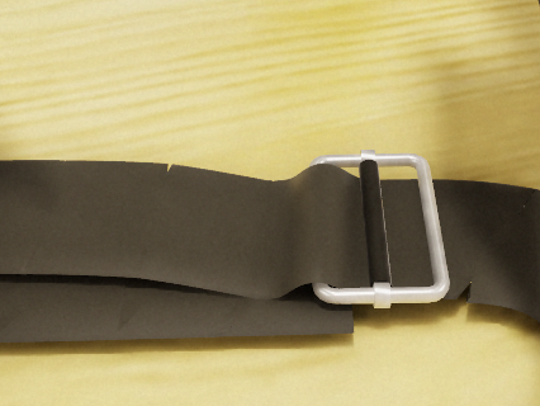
lens-to-silver sliding buckle at pixel [383, 279] distance: 20cm
nearest pick (the spot at pixel [274, 117], the spot at pixel [51, 320]): The spot at pixel [51, 320]
distance between the spot at pixel [42, 287] and the spot at pixel [440, 298]: 8cm
depth to the spot at pixel [42, 287]: 21cm
